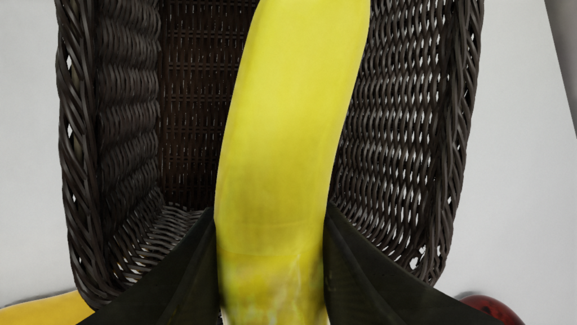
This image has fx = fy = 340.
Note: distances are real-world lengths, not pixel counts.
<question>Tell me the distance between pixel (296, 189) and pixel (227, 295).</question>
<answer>1.4 in</answer>
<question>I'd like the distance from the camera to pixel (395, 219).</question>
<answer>8.5 in</answer>
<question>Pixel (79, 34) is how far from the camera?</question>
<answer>5.3 in</answer>
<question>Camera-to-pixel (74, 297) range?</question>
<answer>8.5 in</answer>
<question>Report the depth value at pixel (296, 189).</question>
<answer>3.5 in</answer>
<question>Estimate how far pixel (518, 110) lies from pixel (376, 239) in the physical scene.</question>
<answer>7.4 in</answer>
